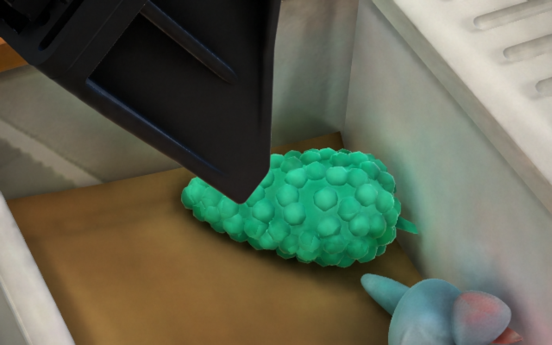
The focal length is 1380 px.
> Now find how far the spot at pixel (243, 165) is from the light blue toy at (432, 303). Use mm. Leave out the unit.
154
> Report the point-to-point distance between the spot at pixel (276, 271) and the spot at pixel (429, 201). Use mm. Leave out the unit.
63
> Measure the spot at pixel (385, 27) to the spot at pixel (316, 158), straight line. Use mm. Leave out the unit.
56
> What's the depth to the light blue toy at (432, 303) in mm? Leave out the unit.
475
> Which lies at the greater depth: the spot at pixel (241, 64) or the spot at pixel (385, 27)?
spot at pixel (385, 27)
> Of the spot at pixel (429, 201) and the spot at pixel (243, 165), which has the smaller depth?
spot at pixel (243, 165)
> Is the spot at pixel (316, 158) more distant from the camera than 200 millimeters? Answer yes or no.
Yes
